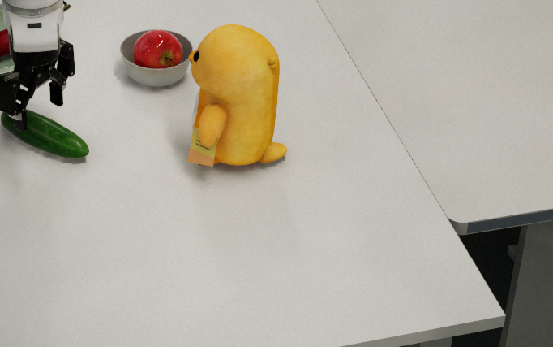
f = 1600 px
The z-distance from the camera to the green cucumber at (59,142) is 2.45m.
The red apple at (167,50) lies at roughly 2.60m from the camera.
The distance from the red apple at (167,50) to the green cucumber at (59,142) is 0.26m.
